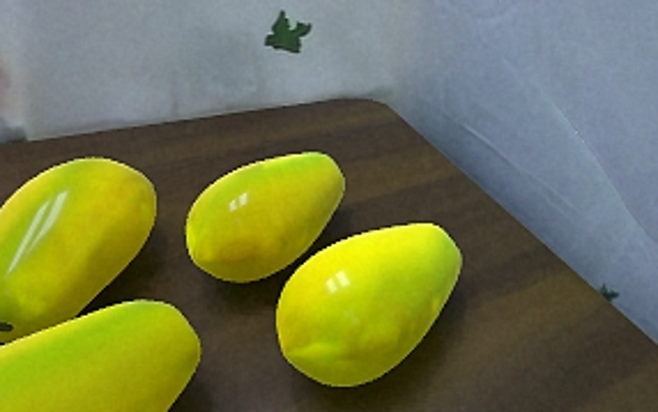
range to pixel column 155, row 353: 21 cm
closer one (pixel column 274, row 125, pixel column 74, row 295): pixel column 74, row 295
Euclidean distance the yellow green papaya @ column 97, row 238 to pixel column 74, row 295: 3 cm
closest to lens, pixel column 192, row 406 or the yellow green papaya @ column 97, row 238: pixel column 192, row 406
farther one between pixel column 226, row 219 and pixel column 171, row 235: pixel column 171, row 235
